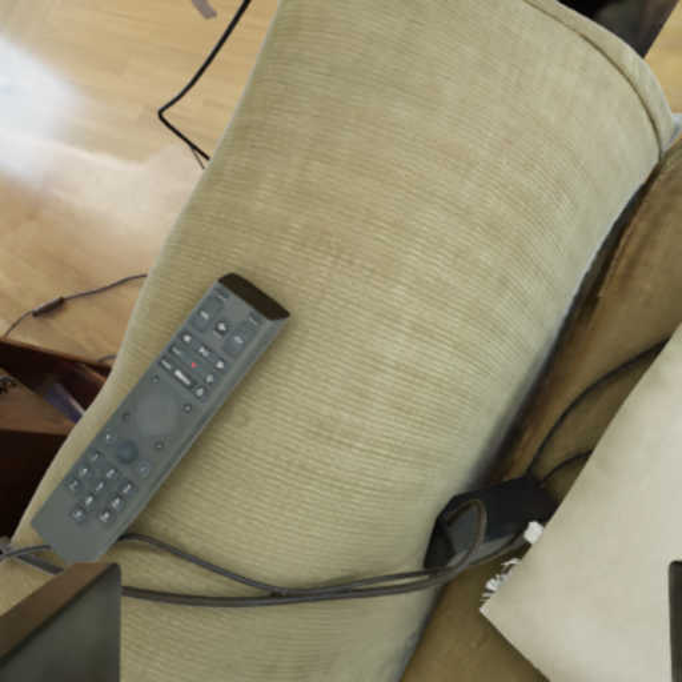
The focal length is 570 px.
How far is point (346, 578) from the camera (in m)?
0.36
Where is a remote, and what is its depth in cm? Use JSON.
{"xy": [231, 321], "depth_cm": 31.4}
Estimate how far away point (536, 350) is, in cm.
45.7
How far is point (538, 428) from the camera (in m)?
0.50
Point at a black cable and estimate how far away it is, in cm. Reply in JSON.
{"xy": [251, 601], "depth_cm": 32.3}
